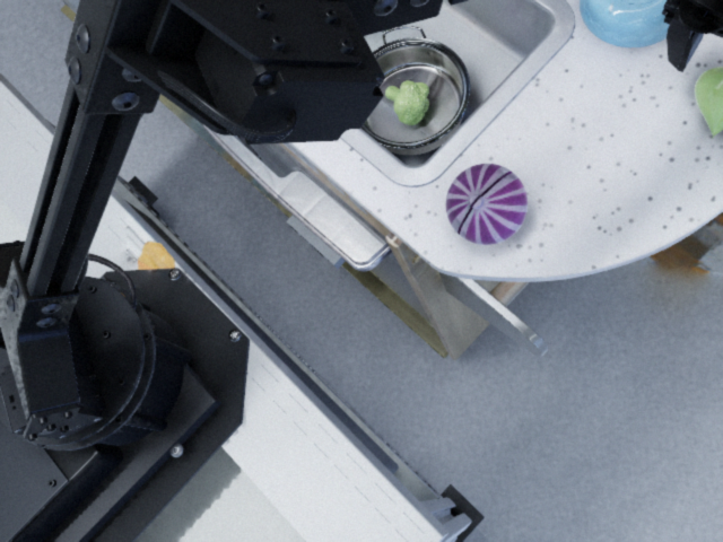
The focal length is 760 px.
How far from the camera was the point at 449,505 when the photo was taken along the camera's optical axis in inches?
33.86

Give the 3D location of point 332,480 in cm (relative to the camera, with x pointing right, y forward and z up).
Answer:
(-1.8, 47.6, -13.1)

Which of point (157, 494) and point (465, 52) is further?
point (465, 52)

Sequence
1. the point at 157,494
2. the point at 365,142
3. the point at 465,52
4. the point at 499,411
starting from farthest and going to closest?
the point at 499,411 → the point at 465,52 → the point at 365,142 → the point at 157,494

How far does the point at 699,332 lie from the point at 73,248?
2.969 ft

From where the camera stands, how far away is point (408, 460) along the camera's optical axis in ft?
3.439

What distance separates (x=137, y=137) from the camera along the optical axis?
1.278 metres

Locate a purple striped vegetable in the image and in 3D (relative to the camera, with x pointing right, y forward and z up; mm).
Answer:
[487, 190], at (82, 497, 53)

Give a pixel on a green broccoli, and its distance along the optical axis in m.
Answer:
[410, 106], 0.616 m

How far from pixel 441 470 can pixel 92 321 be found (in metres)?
0.692

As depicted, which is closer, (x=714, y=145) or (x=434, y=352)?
(x=714, y=145)

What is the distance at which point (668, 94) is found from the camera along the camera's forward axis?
0.538 m

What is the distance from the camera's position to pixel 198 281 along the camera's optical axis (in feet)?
1.780

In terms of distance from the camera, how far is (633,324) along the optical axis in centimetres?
103.7

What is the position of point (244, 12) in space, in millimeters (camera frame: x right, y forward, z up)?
(-33, 215, 73)

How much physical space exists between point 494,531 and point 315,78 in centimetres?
89.9

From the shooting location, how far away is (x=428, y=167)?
0.556 metres

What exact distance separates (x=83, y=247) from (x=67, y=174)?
0.055m

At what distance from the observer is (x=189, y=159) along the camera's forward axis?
124.6cm
